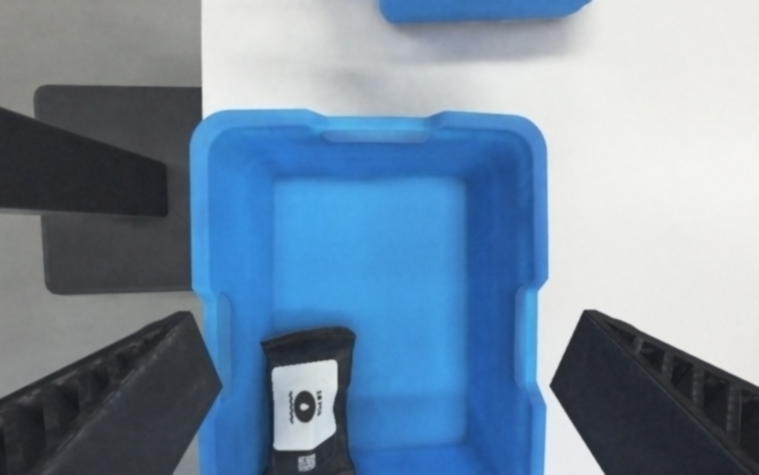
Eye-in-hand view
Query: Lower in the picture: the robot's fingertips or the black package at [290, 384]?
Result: the black package at [290, 384]
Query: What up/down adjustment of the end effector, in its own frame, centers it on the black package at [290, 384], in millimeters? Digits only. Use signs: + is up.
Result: -152
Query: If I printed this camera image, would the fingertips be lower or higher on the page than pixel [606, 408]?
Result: higher
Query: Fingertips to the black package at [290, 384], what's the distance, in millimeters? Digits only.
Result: 186
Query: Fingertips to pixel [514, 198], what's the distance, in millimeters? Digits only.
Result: 163
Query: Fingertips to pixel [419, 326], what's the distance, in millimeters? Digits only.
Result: 193
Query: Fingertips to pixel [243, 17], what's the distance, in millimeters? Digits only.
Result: 300
